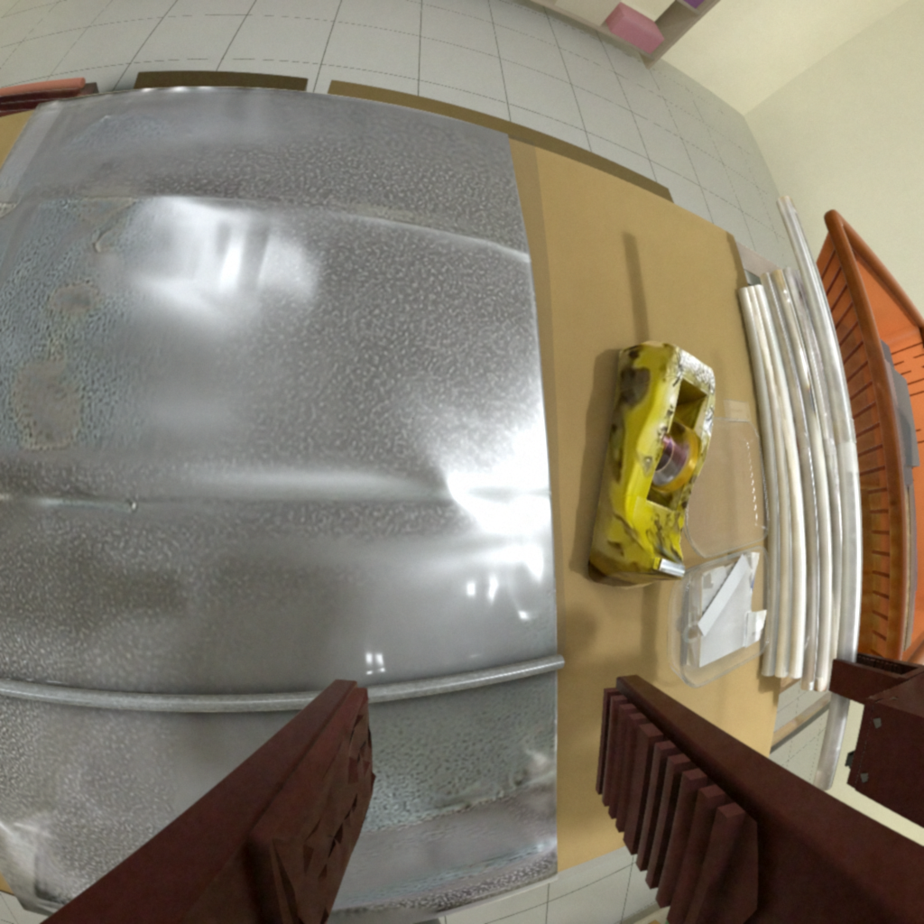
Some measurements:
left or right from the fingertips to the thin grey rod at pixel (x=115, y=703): Left.
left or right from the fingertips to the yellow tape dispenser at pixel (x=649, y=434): Right.
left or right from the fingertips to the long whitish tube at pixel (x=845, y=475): Right.
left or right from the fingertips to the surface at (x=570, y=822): Right.
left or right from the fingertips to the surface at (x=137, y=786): Left.
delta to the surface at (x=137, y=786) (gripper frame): Left by 19.7 cm; down by 12.7 cm; forward by 13.1 cm.
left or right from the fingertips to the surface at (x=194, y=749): Left.
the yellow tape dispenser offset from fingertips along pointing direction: 20.9 cm.
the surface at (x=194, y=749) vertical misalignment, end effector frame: Down by 9.7 cm.
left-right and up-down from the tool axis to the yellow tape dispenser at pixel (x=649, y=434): Right by 11.9 cm; up by 9.7 cm.
